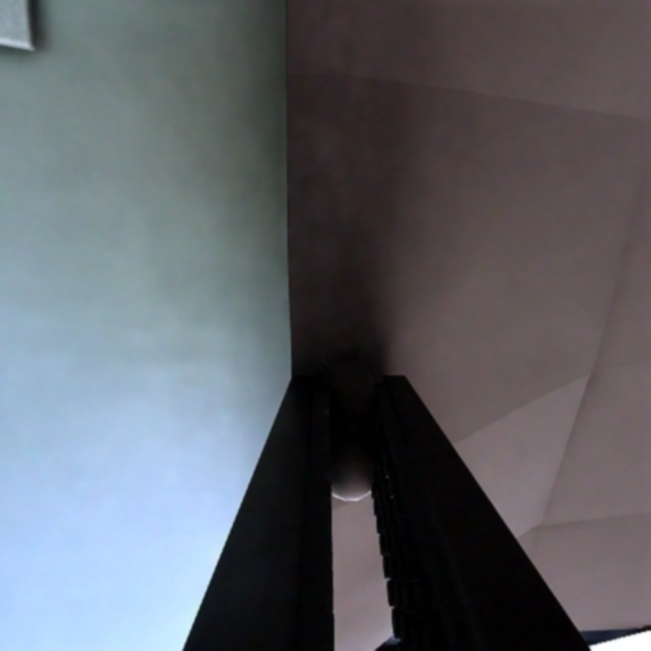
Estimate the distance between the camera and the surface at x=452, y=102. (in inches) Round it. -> 3 inches.
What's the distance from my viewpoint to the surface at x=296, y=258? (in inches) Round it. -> 3 inches.
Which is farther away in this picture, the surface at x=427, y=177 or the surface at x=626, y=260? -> The surface at x=626, y=260.
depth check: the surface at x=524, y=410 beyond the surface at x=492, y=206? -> Yes.
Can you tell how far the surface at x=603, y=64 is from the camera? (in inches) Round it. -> 4 inches.
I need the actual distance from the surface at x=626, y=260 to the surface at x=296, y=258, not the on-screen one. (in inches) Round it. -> 5 inches.
